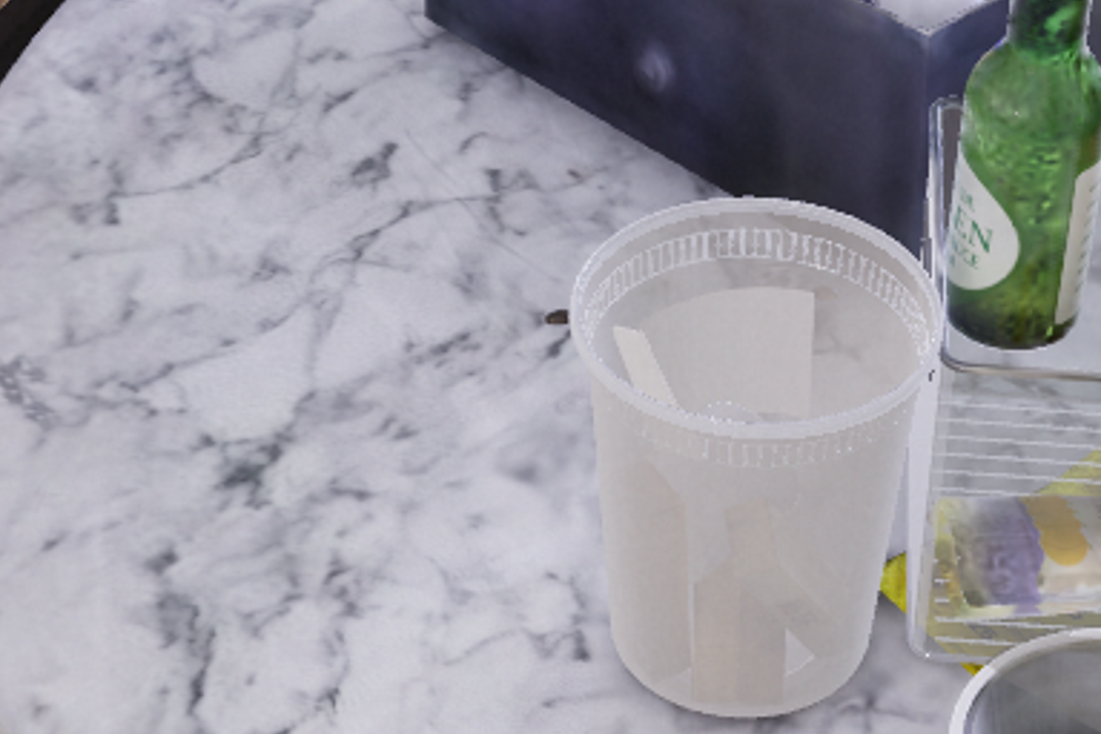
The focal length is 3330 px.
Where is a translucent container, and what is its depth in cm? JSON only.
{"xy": [761, 285], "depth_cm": 109.4}
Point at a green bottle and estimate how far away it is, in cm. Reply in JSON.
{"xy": [1004, 305], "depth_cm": 112.6}
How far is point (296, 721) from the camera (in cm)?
108.1
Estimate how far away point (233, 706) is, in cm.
108.5
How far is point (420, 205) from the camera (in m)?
1.30
